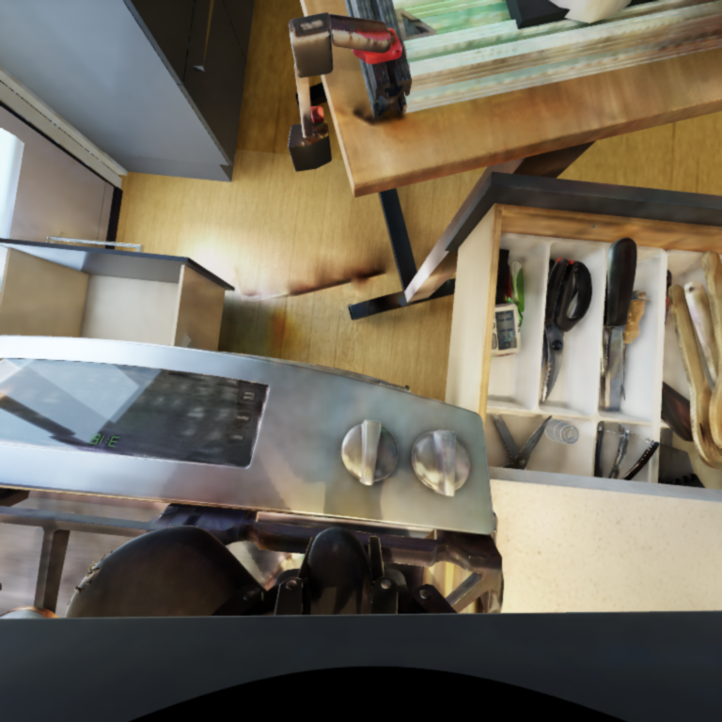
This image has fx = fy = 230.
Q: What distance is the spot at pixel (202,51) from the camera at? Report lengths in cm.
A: 82.8
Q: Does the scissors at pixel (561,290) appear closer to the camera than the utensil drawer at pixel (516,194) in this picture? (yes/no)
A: no
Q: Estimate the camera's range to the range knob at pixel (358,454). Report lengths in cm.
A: 20.6
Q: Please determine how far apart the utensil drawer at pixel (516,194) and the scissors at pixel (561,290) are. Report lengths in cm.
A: 17.7
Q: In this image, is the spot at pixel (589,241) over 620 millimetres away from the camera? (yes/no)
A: no
